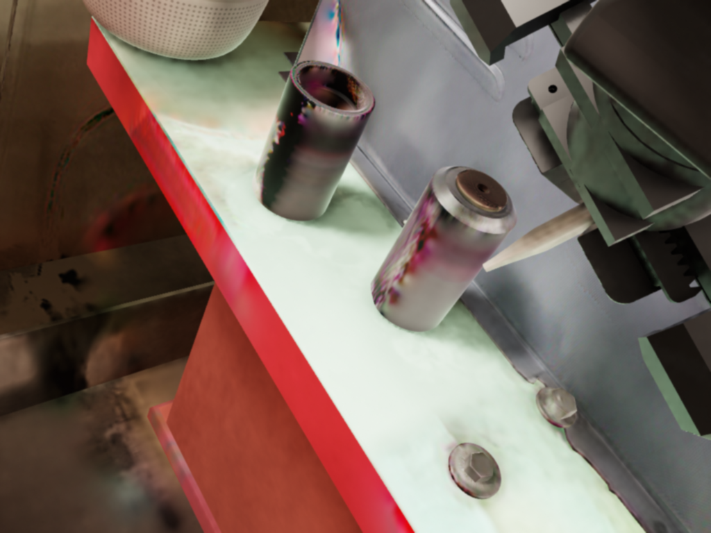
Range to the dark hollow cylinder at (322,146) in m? 0.38
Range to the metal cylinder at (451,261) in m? 0.35
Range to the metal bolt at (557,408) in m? 0.39
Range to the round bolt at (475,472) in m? 0.34
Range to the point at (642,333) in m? 0.37
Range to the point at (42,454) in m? 1.01
